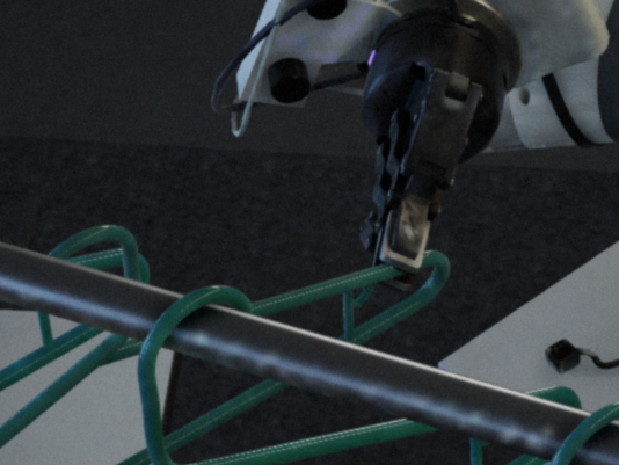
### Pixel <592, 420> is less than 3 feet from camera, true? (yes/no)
no

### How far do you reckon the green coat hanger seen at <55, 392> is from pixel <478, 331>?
6.8 feet

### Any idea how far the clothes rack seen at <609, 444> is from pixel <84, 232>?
1.0 feet

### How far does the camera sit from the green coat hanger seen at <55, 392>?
6.7 feet

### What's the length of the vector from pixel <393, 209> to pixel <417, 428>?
0.7 feet

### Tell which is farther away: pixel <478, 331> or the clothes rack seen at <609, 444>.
pixel <478, 331>

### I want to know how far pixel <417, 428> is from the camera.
6.6 feet

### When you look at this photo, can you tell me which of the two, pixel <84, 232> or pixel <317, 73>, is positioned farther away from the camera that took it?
pixel <317, 73>

